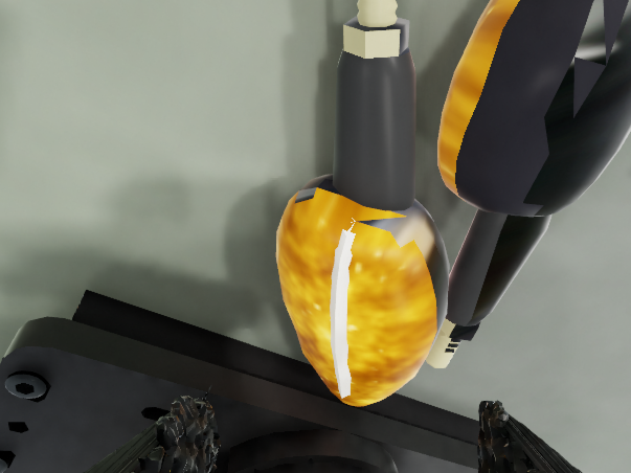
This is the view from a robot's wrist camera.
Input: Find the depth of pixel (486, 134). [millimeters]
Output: Pixel (486, 134) has a depth from the camera of 95 mm.
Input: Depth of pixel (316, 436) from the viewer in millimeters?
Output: The distance from the camera to pixel (316, 436) is 151 mm.
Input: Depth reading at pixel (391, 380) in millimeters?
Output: The range from the camera to pixel (391, 380) is 128 mm.
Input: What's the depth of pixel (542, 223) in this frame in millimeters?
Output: Along the camera's viewing axis, pixel (542, 223) is 111 mm out.
